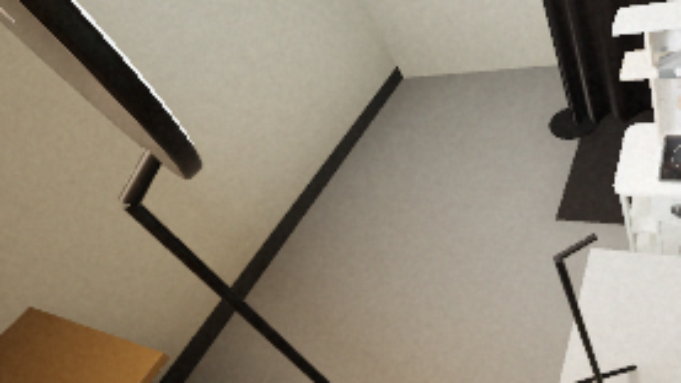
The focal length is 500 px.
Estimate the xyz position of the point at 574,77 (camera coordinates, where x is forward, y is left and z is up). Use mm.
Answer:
(2112, -1128, 540)

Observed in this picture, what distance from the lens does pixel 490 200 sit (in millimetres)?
2223

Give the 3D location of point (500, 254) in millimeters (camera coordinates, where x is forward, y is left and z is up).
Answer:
(1985, -701, -256)

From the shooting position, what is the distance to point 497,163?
2.37 m

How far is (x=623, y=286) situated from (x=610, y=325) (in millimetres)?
116

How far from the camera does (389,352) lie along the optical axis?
1.95m

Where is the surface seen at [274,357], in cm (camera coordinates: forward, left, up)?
(224.6, 20.8, -67.6)

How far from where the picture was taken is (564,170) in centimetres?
211.0

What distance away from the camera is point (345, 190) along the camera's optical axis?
284.1cm

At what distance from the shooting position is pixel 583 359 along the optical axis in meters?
1.11

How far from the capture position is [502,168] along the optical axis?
2327 millimetres

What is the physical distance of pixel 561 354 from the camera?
5.165 ft

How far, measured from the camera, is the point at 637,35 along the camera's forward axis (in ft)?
6.05
